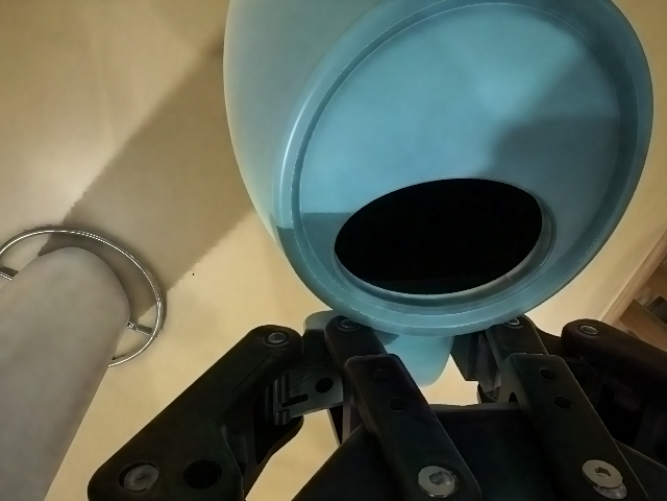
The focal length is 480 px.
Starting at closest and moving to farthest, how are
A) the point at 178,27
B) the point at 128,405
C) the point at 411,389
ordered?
1. the point at 411,389
2. the point at 178,27
3. the point at 128,405

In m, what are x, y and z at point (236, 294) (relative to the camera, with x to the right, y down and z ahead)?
(-0.077, 0.035, 0.379)

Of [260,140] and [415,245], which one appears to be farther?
[415,245]

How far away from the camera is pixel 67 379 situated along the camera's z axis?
25.9cm

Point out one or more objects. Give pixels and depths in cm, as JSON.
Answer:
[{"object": "metal paper towel holder", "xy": [130, 256], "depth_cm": 34.9}]

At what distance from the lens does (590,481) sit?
73mm

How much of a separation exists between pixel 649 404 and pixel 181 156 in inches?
11.60

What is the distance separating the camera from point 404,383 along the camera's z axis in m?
0.10

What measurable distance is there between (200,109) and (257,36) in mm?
213

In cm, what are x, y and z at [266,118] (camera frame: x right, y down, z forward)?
(-1.4, -2.8, 10.2)

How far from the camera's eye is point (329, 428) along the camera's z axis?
0.46 m

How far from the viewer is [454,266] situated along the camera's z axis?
16.8 cm

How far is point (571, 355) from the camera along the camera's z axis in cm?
12.2

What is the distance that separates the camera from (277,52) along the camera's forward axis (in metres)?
0.10

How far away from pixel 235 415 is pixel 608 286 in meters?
0.40

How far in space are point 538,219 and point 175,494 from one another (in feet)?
0.41

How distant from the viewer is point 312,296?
38.6cm

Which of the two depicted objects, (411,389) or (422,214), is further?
(422,214)
